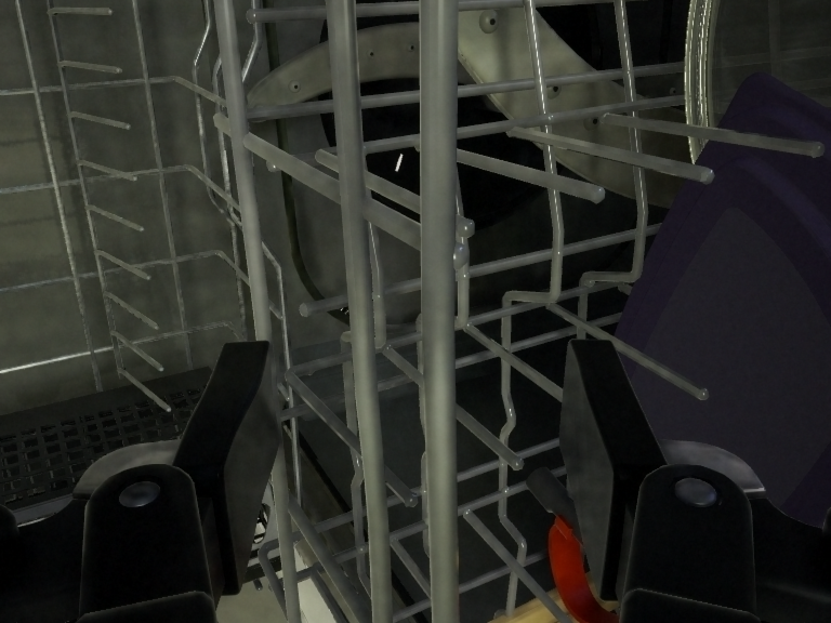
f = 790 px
To center the point at (583, 595) on the gripper's axis, what sideways and vertical motion is required?
Answer: 3.0 inches to the right, 7.8 inches down
To center the point at (469, 599) on the gripper's axis, what sideways and vertical motion is required?
Answer: 1.4 inches to the right, 12.6 inches down
To center the point at (247, 67) on the gripper's axis, what sideways and vertical motion is required?
Answer: 3.5 inches to the left, 0.4 inches up
How far ahead along the tool axis is the point at (247, 67) from the TCP?
Answer: 12.2 inches
tcp to the point at (469, 599) along the approach axis, how far
Answer: 10.7 inches
How far should I advance the hand so its fingertips are level with the point at (583, 595)?
Answer: 5.9 inches
